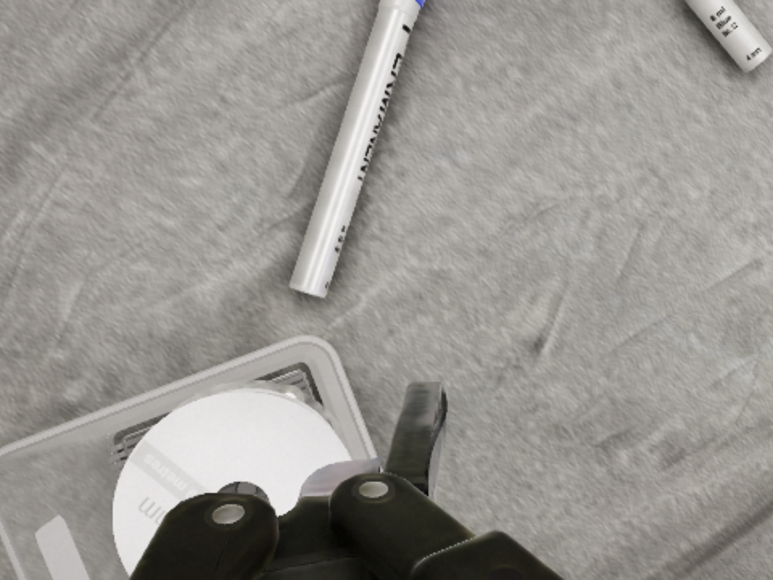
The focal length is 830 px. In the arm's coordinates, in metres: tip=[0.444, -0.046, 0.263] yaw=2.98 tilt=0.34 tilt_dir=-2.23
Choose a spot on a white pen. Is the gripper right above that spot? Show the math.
White pen: at (347, 187)
Spot straight below the gripper: (483, 346)
Error right in the image ~ -0.056 m
Error up in the image ~ 0.060 m
Image right, in the arm's axes = (cos(yaw), sin(yaw)) = (cos(2.98), sin(2.98)) = (-0.987, 0.161)
Image up, in the arm's axes = (-sin(yaw), cos(yaw)) = (-0.161, -0.987)
Move = error right * image right + error up * image up = -0.056 * (-0.987, 0.161) + 0.060 * (-0.161, -0.987) = (0.046, -0.068) m
Goal = tip + move = (0.444, -0.046) + (0.046, -0.068) = (0.490, -0.114) m
Length of the move = sqrt(0.046**2 + (-0.068)**2) = 0.082 m
Lined up (within 0.02 m)? 0.082 >= 0.02, so no
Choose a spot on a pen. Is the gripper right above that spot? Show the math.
Pen: at (744, 34)
Spot straight below the gripper: (483, 346)
Error right in the image ~ 0.102 m
Error up in the image ~ 0.130 m
Image right, in the arm's axes = (cos(yaw), sin(yaw)) = (cos(2.98), sin(2.98)) = (-0.987, 0.161)
Image up, in the arm's axes = (-sin(yaw), cos(yaw)) = (-0.161, -0.987)
Move = error right * image right + error up * image up = 0.102 * (-0.987, 0.161) + 0.130 * (-0.161, -0.987) = (-0.122, -0.112) m
Goal = tip + move = (0.444, -0.046) + (-0.122, -0.112) = (0.322, -0.158) m
Length of the move = sqrt((-0.122)**2 + (-0.112)**2) = 0.166 m
Lined up (within 0.02 m)? 0.166 >= 0.02, so no
